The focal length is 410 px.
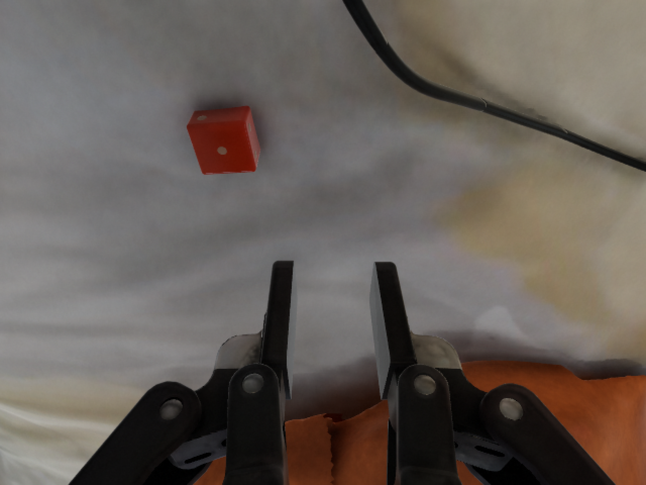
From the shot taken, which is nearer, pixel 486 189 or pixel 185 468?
pixel 185 468

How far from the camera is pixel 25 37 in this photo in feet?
0.338

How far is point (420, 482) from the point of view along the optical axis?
78mm

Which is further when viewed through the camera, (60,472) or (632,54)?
(60,472)

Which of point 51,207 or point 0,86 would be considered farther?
point 51,207

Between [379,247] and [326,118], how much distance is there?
0.062 metres

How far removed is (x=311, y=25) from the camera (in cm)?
10.7

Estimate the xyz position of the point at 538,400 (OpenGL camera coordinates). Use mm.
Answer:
(49, -36, -94)

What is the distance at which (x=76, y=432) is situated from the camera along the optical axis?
293 millimetres

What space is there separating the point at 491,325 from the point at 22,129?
213 millimetres

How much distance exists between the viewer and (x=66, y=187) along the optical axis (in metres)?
0.143

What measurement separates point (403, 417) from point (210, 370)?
171 millimetres

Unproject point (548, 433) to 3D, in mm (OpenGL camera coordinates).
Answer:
(48, -41, -88)

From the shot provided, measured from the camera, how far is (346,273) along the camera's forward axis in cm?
18.2

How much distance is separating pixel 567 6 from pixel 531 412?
108 millimetres

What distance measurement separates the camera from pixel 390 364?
105 millimetres

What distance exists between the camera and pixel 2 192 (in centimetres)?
14.2

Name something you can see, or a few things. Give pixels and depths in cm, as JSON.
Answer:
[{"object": "small red die", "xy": [225, 152], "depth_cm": 11.3}]
